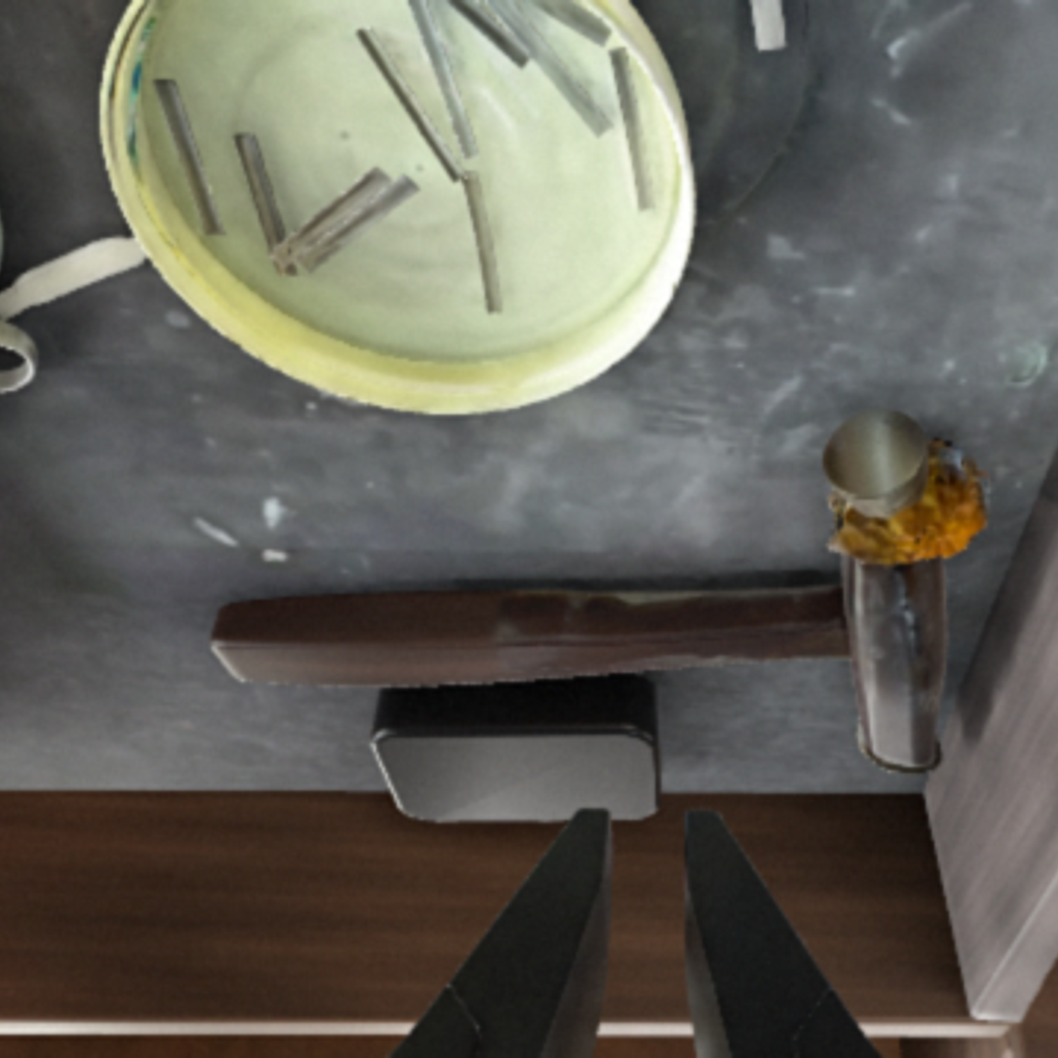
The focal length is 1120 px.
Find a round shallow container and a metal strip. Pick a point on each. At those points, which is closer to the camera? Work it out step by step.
Round shallow container: at (433, 345), depth ≈ 25.3 cm
Metal strip: at (301, 236), depth ≈ 22.9 cm
Depths: 22.9 < 25.3
Closer to the camera: metal strip
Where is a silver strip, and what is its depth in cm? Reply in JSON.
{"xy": [492, 289], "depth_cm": 24.0}
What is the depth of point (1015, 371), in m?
0.263
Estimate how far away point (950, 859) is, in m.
0.397
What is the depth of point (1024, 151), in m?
0.219
